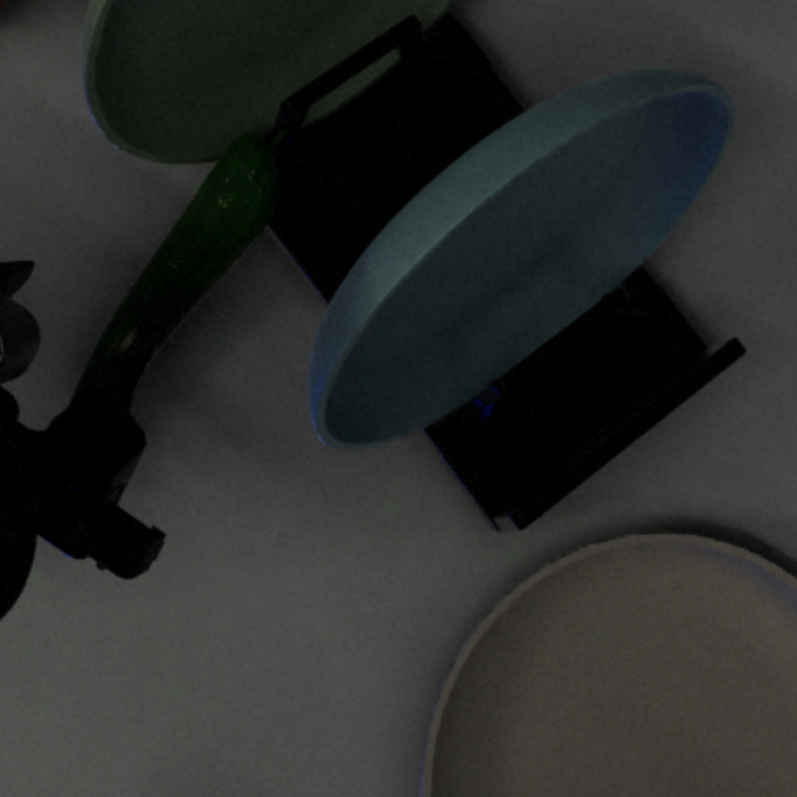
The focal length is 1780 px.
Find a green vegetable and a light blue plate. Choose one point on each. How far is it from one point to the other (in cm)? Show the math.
Green vegetable: pixel (214, 250), depth ≈ 72.6 cm
Light blue plate: pixel (509, 243), depth ≈ 71.0 cm
Difference across the image ≈ 12.1 cm
Depth difference = 72.6 - 71.0 = 1.6 cm
Straight-line distance = √(difference across the image² + depth difference²) = √(12.1² + 1.6²) = 12.2 cm
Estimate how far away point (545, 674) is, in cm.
75.4
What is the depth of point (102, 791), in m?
0.715
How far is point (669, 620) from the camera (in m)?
0.770
